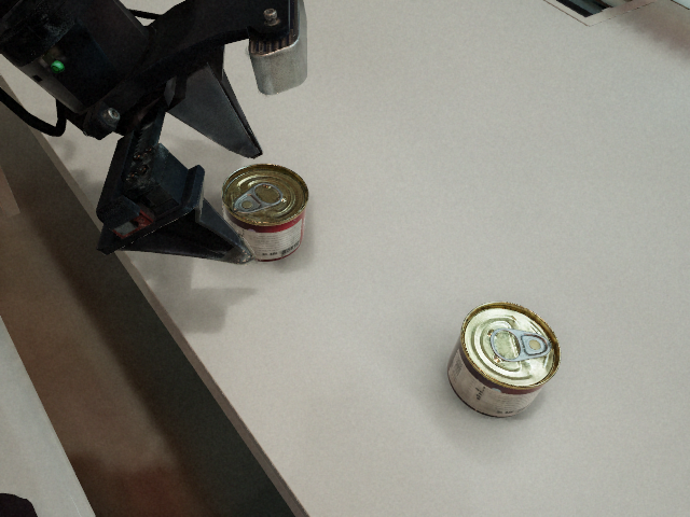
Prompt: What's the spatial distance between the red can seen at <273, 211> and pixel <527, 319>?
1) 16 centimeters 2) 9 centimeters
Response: 1

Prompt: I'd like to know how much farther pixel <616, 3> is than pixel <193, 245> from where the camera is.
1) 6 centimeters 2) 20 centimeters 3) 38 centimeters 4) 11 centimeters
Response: 3

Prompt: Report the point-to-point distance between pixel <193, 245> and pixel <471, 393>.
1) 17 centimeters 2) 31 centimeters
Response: 1

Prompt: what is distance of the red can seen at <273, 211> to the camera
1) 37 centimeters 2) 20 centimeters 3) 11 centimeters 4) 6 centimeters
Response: 1

